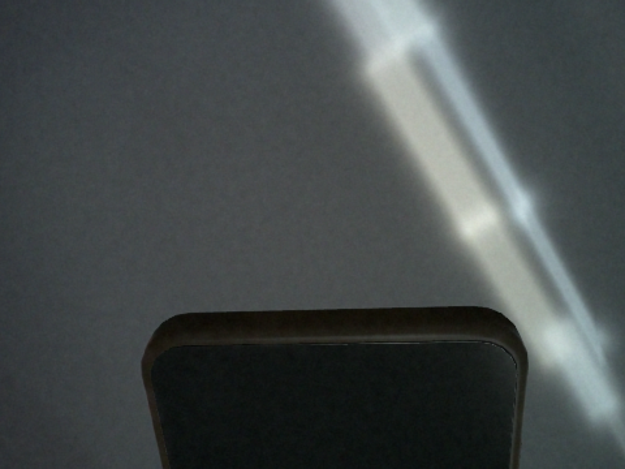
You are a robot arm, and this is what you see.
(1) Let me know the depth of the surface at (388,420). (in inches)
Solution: 5 in
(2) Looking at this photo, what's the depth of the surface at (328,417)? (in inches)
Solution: 5 in
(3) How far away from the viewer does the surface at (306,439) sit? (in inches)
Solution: 5 in
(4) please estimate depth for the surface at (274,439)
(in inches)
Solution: 5 in
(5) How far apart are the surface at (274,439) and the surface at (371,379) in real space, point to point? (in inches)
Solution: 1 in
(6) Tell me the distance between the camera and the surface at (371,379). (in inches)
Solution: 5 in
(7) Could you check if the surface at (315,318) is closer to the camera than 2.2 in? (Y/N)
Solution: N
